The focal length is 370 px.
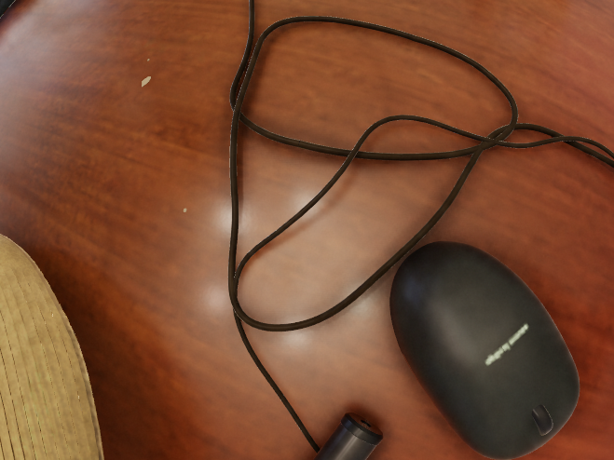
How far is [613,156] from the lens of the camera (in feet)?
0.48

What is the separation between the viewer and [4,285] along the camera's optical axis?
0.423 ft

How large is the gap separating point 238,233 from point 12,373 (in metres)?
0.12

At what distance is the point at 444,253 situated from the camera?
0.475 feet

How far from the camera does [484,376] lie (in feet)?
0.38

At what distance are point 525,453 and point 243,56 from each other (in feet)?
0.80

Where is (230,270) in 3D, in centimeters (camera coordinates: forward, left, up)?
(16.9, 3.5, -1.9)

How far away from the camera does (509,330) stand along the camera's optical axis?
118 mm

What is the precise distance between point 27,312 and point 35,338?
0.044 feet

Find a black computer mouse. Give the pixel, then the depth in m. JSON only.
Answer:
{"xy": [509, 354], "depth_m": 0.116}

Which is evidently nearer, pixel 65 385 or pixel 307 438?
pixel 65 385

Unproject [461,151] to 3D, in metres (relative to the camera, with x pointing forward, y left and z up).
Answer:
(0.165, -0.074, 0.038)

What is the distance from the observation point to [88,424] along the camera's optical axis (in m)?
0.12

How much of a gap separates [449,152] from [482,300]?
0.07 metres

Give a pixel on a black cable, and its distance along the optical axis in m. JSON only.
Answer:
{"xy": [318, 197], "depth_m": 0.161}

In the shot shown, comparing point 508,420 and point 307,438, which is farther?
point 307,438

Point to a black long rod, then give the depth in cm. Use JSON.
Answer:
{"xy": [334, 453], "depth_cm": 13.0}

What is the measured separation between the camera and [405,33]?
0.600ft

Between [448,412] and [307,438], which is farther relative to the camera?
[307,438]

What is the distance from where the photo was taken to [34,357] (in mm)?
117
